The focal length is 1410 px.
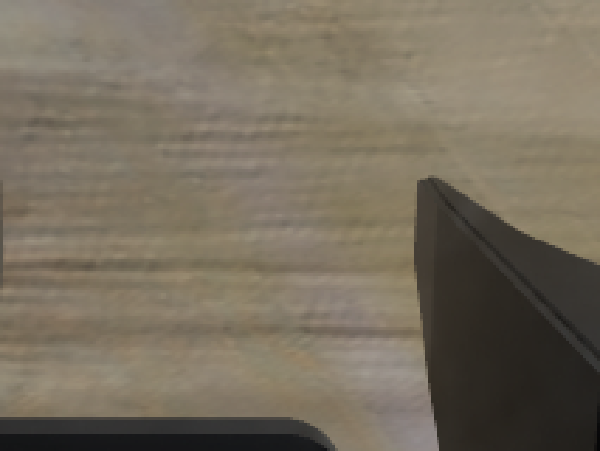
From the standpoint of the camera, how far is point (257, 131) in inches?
14.04

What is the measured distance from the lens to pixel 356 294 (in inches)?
15.00

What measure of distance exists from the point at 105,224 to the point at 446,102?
9.2 centimetres

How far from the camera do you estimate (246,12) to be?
1.122 feet

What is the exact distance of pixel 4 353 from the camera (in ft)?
1.247

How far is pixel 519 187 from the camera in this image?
1.216 feet

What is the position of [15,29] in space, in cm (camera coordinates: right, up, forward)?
(-6.9, 4.8, 33.8)

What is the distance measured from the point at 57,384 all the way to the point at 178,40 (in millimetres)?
105

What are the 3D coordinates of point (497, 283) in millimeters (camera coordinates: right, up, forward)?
(20, -6, 151)

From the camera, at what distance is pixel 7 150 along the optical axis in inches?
13.89

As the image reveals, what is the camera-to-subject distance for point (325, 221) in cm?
37.0

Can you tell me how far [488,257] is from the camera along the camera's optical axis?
15.4 cm

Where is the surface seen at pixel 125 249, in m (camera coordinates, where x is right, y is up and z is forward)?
(-0.046, -0.006, 0.369)

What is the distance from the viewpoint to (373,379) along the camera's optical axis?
394mm
